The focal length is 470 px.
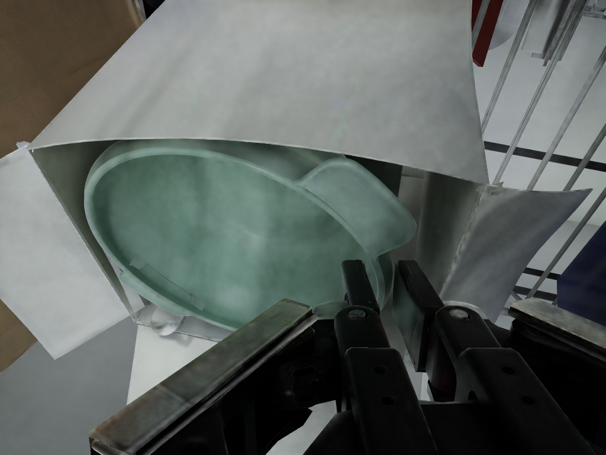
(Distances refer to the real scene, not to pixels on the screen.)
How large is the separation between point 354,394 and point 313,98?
9.1 cm

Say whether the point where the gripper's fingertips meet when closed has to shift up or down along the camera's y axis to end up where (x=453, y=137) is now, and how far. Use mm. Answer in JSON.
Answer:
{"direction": "up", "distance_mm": 47}

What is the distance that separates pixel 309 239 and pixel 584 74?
0.967 meters

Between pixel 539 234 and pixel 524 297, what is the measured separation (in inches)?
40.62

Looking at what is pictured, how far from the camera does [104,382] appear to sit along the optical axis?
3.064 ft

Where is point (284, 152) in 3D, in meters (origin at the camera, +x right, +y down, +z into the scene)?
(-0.006, -0.022, 0.140)

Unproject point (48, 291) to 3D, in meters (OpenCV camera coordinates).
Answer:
(-0.113, 0.029, 0.210)

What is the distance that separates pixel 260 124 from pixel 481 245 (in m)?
0.076

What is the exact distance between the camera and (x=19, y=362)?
0.959 m

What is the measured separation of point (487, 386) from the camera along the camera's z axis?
0.301 ft

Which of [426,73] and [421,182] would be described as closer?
[426,73]

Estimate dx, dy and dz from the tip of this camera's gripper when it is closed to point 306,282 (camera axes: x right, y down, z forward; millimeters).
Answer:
(-25, 5, 58)

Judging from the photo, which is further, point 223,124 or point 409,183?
point 409,183

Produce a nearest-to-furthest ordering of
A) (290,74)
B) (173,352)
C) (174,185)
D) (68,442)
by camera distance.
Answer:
1. (290,74)
2. (174,185)
3. (173,352)
4. (68,442)

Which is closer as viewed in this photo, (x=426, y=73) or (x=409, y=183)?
(x=426, y=73)

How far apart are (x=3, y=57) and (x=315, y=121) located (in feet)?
0.509

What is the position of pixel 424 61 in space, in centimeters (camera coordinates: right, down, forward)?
(4.1, -5.7, 16.2)

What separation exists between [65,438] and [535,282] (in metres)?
1.039

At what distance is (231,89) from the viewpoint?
15.3cm

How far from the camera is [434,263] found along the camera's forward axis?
0.185 meters

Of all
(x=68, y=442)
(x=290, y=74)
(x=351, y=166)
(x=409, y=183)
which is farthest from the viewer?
(x=68, y=442)

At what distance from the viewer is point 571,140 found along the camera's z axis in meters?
1.067

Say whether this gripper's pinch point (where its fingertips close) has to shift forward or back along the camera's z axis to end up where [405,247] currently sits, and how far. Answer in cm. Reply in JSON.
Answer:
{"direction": "forward", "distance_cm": 9.7}

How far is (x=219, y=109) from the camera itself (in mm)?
145

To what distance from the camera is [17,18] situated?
0.670ft

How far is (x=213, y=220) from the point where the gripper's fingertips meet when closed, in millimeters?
101

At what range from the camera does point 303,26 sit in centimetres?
18.1
